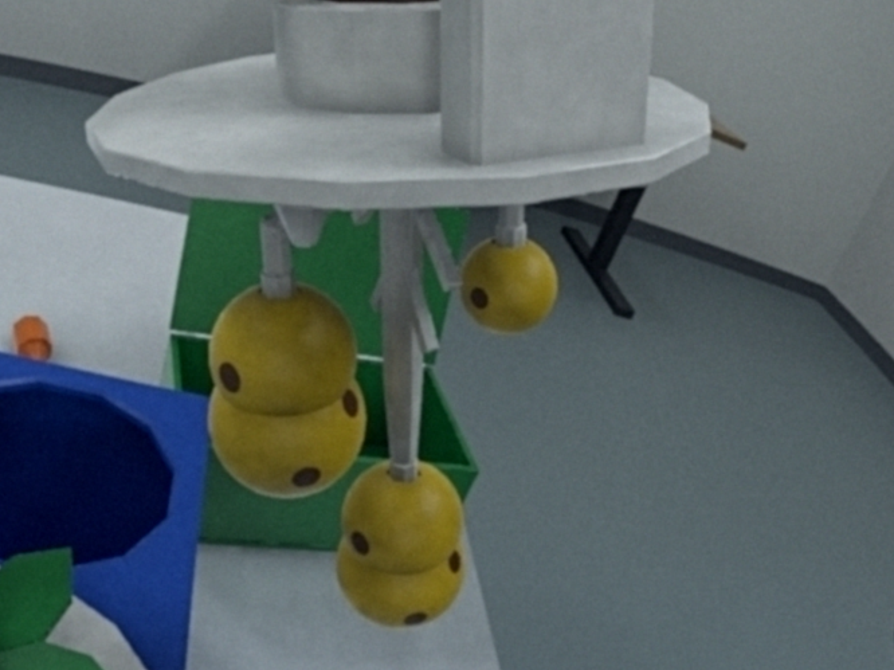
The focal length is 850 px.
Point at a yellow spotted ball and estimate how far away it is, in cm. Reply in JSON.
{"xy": [508, 288], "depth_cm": 16.0}
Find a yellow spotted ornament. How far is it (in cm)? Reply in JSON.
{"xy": [419, 580], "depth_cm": 17.9}
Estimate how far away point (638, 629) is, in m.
1.580
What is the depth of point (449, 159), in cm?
10.1
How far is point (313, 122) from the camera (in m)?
0.120
